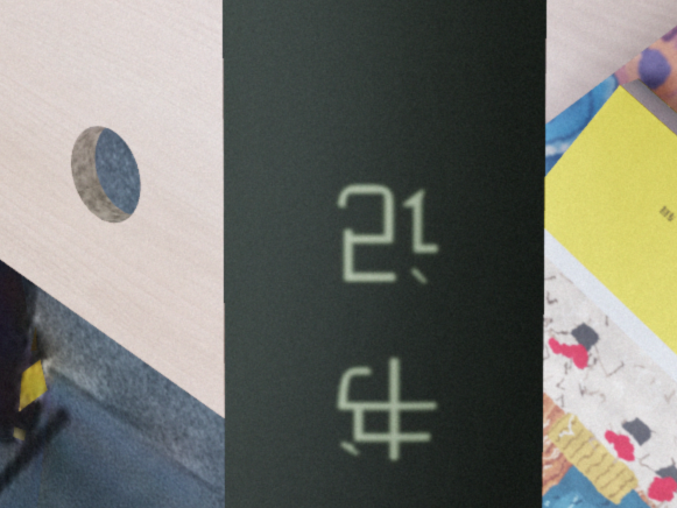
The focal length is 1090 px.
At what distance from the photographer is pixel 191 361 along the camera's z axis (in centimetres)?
53.7

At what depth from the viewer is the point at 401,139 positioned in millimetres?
111

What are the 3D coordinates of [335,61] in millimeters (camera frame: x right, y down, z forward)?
(0, -19, 111)

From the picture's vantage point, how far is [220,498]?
1.57m

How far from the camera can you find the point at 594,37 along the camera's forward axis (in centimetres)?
37.5

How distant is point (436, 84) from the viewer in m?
0.11

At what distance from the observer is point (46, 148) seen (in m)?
0.56

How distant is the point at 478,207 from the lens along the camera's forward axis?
112mm

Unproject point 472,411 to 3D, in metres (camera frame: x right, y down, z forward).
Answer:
(0.014, 0.016, 0.113)

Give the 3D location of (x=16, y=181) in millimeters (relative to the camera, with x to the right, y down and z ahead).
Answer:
(-171, -39, 580)

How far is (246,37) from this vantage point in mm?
113

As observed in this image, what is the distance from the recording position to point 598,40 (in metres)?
0.37
